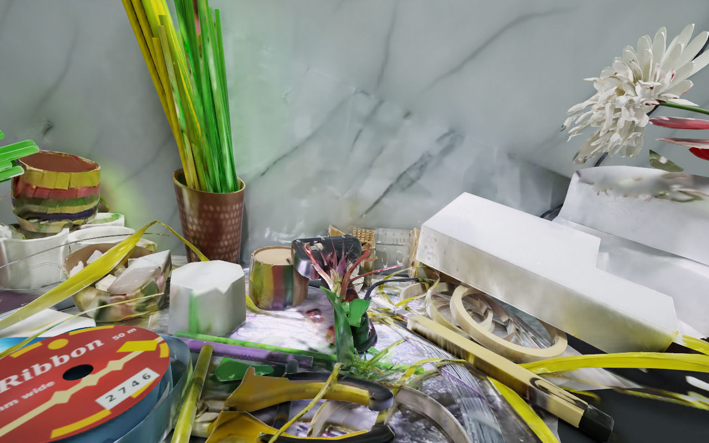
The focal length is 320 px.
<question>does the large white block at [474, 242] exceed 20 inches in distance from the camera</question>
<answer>No.</answer>
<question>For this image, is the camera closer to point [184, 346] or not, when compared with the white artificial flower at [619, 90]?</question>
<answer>Yes.</answer>
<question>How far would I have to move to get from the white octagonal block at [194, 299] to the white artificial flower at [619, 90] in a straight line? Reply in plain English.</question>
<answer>Just about 15.2 inches.</answer>
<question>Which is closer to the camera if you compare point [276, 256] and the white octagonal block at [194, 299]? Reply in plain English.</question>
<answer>Closer: the white octagonal block at [194, 299]</answer>
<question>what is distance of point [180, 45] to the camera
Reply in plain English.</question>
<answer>13.6 inches from the camera.</answer>
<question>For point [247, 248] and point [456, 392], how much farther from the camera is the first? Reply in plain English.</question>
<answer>7.6 inches, approximately.</answer>
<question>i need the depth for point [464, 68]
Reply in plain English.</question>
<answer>14.4 inches from the camera.</answer>
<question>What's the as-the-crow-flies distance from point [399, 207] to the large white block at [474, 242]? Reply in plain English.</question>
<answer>5.0 inches</answer>
